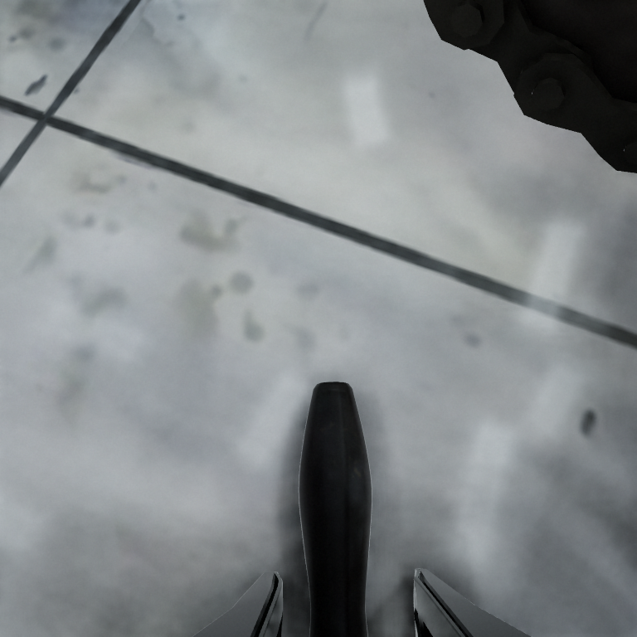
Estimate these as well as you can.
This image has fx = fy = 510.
Which direction, up or down in its own view, must the hand go to point right at the point at (405,44)? Reply in plain English.
I'd say up.
What's the horizontal offset of the point at (405,44) from the tool tip in this view? Reply in plain English.
3.2 cm to the right to line up with the point at (405,44).
What move do the gripper fingers need, in their own frame, to reach the point at (13,419)? Reply in plain English.
Go 11.8 cm to the left, 4.6 cm up and 3.0 cm forward.
From the tips of the fingers, how far is it to the point at (8,28)? Reply in plain English.
Looks like 28.9 cm.
